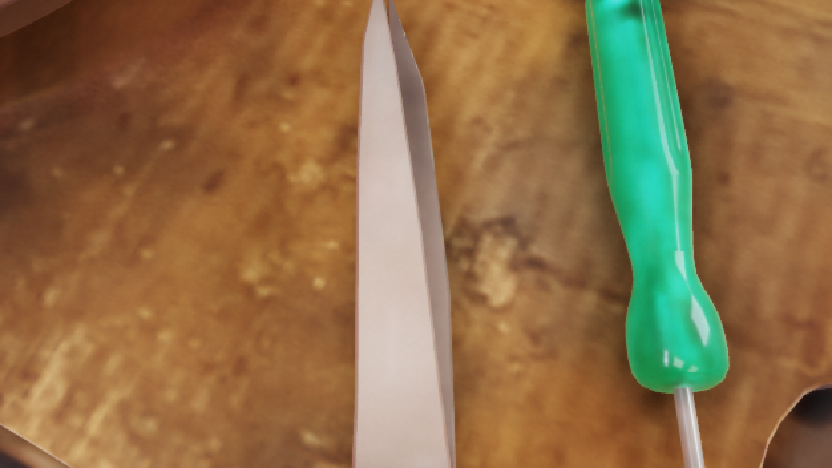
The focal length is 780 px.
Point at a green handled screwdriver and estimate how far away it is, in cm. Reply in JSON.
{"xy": [675, 326], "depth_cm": 12.7}
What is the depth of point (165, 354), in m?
0.14
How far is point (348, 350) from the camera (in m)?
0.14
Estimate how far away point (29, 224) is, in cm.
15.4
